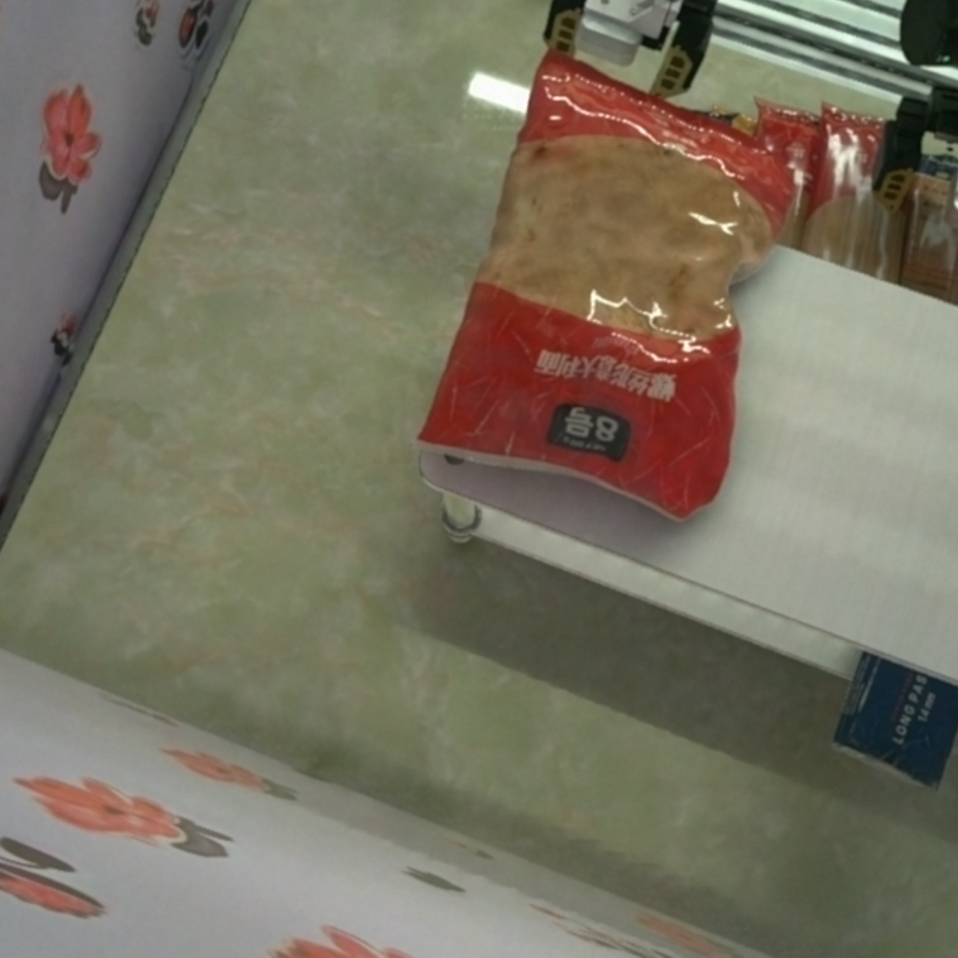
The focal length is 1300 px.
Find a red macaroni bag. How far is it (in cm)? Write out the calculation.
Pixel: (613, 231)
Opposite edges: (563, 474), (685, 109)
Span in pixels = √((685 − 563)² + (474 − 109)²) = 385 px
Physical span ≈ 22.1 cm
Distance from the camera = focal length × physical span / span in pixels = 1300 × 22.1 / 385 = 74.6 cm
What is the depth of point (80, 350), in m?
1.14
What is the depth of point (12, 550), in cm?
104.1
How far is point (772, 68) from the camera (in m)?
1.15
